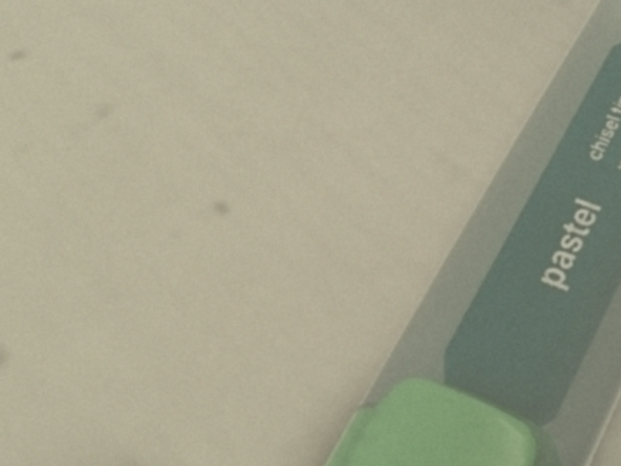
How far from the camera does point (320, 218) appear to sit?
0.156 meters

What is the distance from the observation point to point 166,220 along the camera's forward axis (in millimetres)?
158

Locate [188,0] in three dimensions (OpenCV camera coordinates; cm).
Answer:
(-1.9, -3.6, 18.3)

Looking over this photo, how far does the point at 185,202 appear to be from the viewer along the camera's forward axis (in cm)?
16.0

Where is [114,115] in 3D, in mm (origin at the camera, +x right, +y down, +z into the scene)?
(-28, -17, 171)

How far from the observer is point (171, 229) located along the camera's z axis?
15.8 centimetres

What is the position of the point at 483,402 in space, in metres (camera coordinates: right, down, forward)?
(0.017, 0.017, 0.115)

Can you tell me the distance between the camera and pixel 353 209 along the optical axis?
6.14 inches

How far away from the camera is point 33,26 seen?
0.603ft

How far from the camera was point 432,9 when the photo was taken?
17.6cm

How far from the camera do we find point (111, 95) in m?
0.173

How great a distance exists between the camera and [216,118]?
16.8cm
